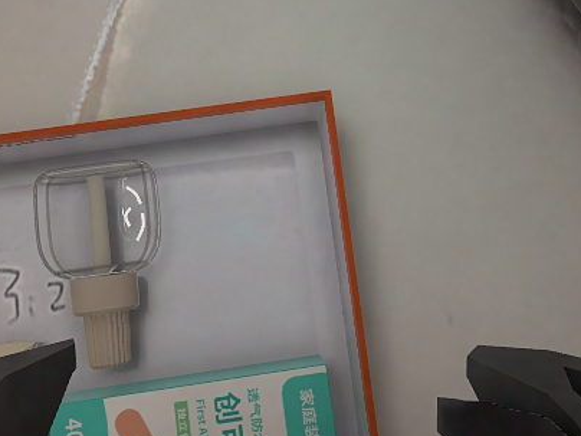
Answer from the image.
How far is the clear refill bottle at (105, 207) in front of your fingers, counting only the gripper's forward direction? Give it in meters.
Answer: 0.169 meters
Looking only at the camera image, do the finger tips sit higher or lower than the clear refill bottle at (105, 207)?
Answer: lower
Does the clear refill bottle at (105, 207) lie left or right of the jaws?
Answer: left
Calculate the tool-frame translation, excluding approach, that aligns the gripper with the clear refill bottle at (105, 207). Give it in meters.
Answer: 0.059 meters to the left, 0.024 meters down
